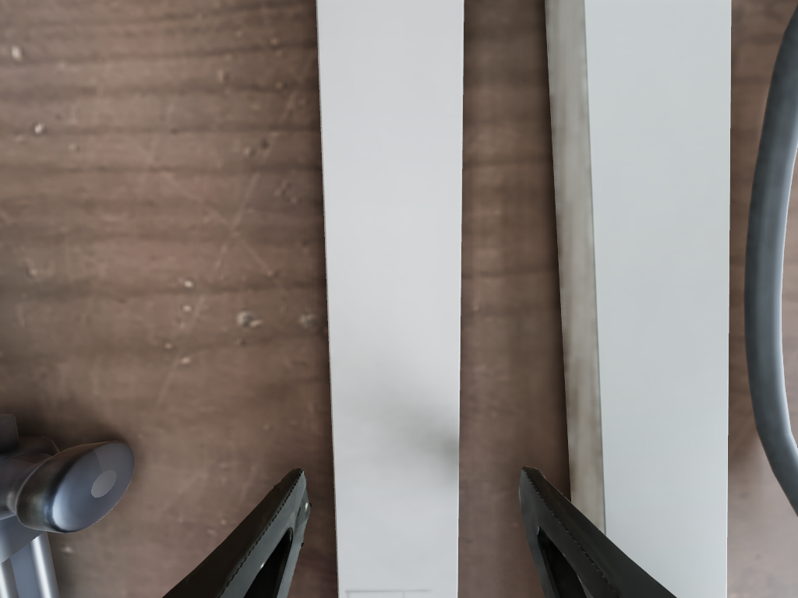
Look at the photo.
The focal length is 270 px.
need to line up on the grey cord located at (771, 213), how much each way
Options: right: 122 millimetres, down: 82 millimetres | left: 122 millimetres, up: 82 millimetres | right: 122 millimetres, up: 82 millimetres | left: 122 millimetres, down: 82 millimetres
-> right: 122 millimetres, up: 82 millimetres
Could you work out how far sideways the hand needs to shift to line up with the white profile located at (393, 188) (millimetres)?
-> Left: 6 millimetres.
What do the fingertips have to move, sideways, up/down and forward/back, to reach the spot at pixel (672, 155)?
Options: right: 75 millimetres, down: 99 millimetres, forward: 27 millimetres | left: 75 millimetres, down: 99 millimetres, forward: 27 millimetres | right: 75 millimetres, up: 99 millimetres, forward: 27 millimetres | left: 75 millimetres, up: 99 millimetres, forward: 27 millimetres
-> right: 75 millimetres, up: 99 millimetres, forward: 27 millimetres
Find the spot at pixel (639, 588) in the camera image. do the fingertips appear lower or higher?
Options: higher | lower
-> higher
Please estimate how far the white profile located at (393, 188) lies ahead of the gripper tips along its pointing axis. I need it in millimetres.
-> 23 millimetres.
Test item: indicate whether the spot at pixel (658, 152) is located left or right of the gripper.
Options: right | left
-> right
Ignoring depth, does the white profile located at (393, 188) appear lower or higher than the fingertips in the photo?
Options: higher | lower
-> higher
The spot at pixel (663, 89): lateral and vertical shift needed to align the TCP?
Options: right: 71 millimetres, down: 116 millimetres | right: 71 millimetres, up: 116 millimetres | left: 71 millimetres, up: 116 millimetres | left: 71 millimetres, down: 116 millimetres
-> right: 71 millimetres, up: 116 millimetres
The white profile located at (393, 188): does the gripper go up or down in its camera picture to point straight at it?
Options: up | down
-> up
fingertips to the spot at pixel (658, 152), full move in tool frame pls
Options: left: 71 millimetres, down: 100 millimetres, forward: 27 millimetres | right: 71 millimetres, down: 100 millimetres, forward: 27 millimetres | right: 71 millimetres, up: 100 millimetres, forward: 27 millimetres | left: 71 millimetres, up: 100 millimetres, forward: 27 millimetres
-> right: 71 millimetres, up: 100 millimetres, forward: 27 millimetres
